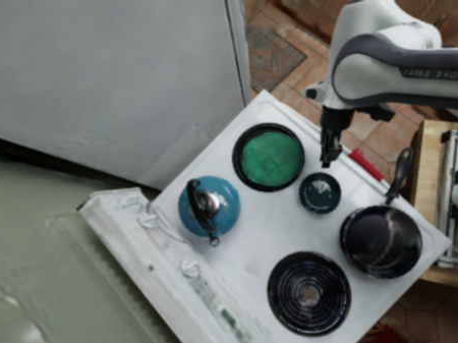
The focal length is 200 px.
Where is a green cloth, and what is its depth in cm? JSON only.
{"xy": [264, 161], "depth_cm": 67.4}
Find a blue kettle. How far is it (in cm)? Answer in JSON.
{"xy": [228, 202], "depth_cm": 58.8}
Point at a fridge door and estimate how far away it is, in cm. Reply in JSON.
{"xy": [238, 11], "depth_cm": 69.0}
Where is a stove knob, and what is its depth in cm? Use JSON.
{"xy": [148, 218], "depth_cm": 51.1}
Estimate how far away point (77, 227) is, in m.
0.576
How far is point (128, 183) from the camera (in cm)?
102.9
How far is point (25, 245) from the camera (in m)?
0.422
